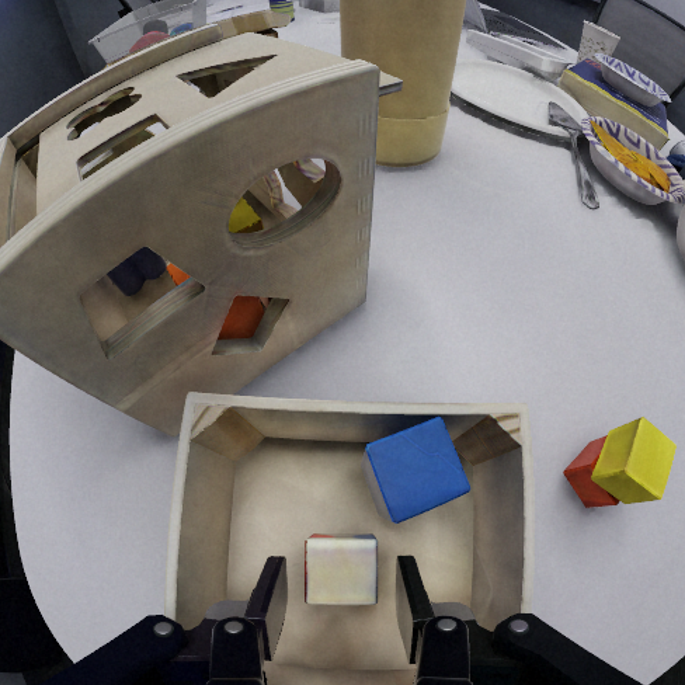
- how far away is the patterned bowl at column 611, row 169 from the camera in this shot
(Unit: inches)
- about 10.3 inches
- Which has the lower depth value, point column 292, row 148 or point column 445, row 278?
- point column 292, row 148
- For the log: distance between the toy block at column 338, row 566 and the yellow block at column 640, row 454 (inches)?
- about 5.5 inches
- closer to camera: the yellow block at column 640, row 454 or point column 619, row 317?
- the yellow block at column 640, row 454
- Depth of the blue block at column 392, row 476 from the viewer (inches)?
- about 4.3 inches
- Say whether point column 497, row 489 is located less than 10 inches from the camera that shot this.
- yes
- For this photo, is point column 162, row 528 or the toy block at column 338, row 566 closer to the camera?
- the toy block at column 338, row 566
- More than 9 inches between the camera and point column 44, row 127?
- no
